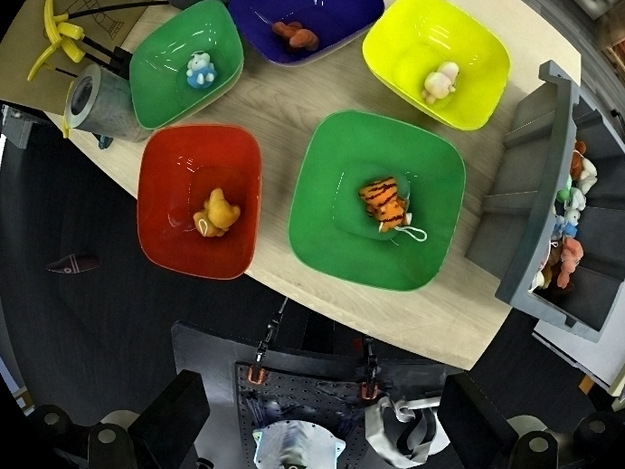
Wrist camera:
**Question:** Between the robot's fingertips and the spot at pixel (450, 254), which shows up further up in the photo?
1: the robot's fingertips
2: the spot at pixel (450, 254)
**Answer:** 2

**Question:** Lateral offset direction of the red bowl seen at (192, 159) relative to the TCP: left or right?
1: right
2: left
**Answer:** 2

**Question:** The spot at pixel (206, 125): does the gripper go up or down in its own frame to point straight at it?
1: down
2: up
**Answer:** 2

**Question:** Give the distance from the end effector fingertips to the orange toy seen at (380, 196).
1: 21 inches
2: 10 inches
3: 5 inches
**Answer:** 2

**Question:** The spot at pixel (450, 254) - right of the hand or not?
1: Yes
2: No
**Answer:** 1

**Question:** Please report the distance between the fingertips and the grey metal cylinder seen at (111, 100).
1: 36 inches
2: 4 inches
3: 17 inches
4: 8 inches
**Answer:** 3

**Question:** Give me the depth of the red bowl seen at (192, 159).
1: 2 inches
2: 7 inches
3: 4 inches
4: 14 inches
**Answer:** 4

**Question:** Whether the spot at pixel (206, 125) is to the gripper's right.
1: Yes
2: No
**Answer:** 2

